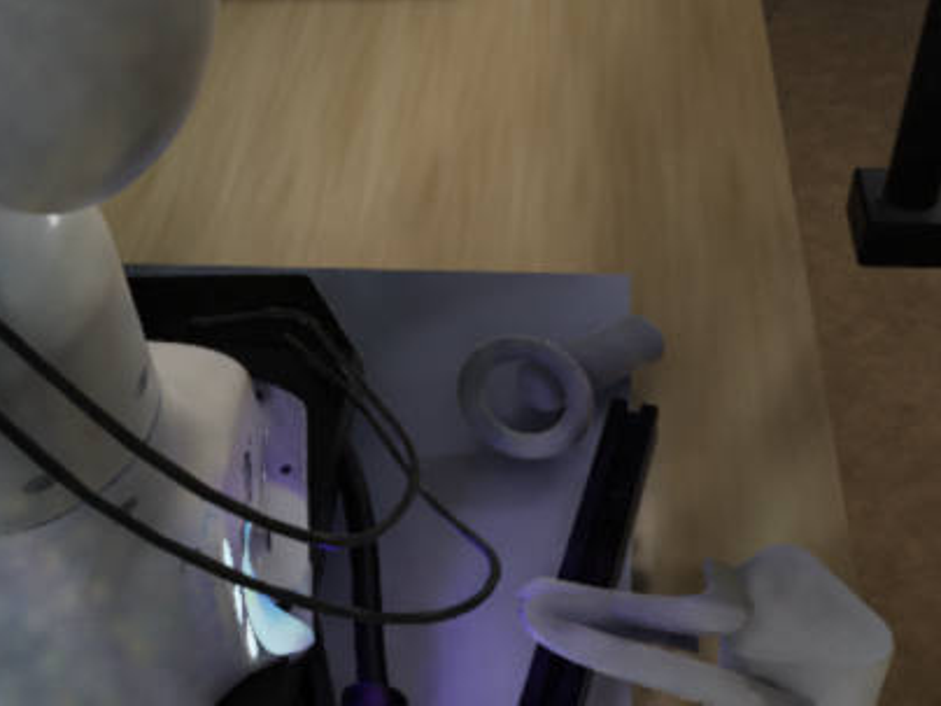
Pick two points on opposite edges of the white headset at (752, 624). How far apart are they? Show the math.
Actual span ≈ 15.0 cm
Opposite edges: (524, 624), (884, 624)
Apparent span = 884 - 524 = 360 px
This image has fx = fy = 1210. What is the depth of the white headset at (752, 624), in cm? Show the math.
Depth = focal length · actual span / apparent span = 1210 · 15.0 / 360 = 50.4 cm
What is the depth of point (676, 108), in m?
0.90
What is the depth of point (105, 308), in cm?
40.2
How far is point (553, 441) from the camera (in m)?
0.64
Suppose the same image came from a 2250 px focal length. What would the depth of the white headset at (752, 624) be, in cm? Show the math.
Depth = focal length · actual span / apparent span = 2250 · 15.0 / 360 = 93.8 cm
